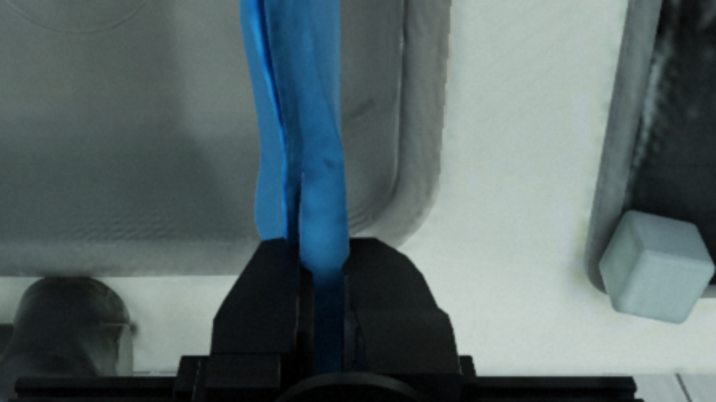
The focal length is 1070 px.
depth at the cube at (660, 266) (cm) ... 32.4
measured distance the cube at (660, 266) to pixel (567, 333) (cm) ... 6.2
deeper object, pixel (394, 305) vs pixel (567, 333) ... pixel (567, 333)
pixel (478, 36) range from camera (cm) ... 31.2
